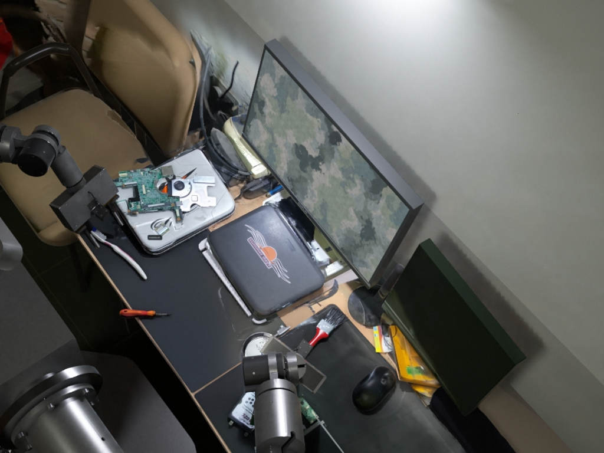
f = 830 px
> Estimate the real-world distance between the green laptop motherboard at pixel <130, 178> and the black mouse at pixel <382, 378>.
2.6 feet
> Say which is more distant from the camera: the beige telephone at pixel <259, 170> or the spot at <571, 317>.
The beige telephone at pixel <259, 170>
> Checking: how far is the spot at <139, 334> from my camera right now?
9.0 feet
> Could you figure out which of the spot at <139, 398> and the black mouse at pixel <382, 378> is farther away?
The spot at <139, 398>
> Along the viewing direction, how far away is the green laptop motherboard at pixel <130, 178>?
6.8 feet
